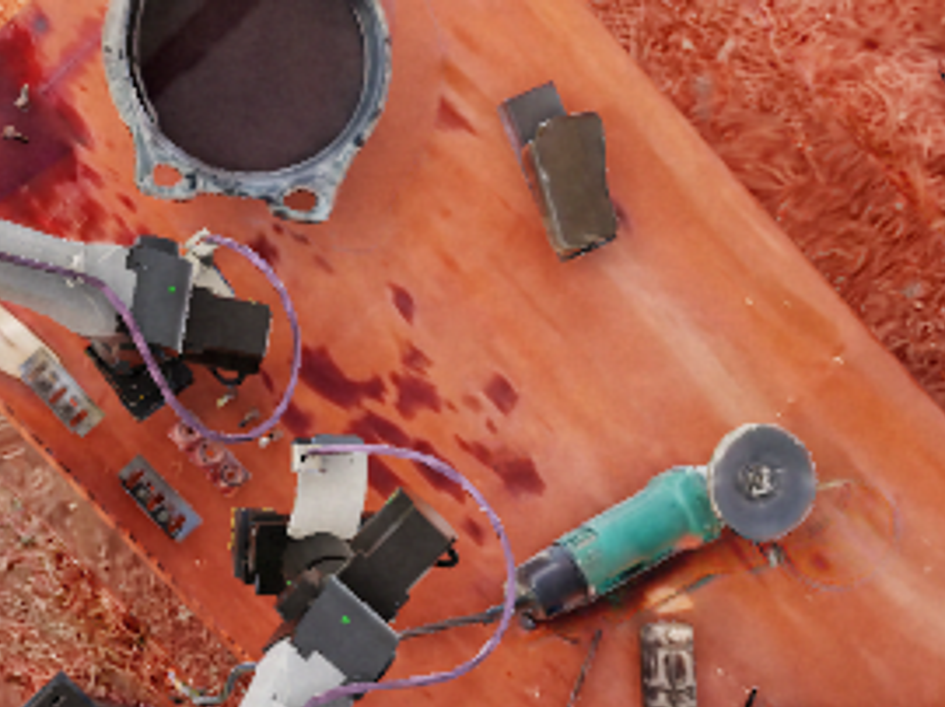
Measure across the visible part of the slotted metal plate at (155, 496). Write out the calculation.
Physical span ~ 7.7 cm
Edges: (128, 466), (188, 531)
Span in the image = sqrt((188 - 128)**2 + (531 - 466)**2) = 88 px
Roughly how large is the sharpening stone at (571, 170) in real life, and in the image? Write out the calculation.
Physical span ~ 11.3 cm
Edges: (554, 119), (595, 241)
Span in the image = sqrt((595 - 554)**2 + (241 - 119)**2) = 129 px
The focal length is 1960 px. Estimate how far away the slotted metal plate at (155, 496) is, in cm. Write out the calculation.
Distance from the camera = focal length * physical span / span in the image = 1960 * 7.7 / 88 = 171.5 cm
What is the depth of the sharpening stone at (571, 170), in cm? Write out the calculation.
Distance from the camera = focal length * physical span / span in the image = 1960 * 11.3 / 129 = 171.7 cm
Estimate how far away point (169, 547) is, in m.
1.698
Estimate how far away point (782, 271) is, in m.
1.809
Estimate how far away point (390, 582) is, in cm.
139.1
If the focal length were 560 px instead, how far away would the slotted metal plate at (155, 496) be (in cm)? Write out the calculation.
Distance from the camera = focal length * physical span / span in the image = 560 * 7.7 / 88 = 49.0 cm
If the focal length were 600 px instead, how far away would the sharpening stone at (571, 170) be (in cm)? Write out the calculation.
Distance from the camera = focal length * physical span / span in the image = 600 * 11.3 / 129 = 52.6 cm
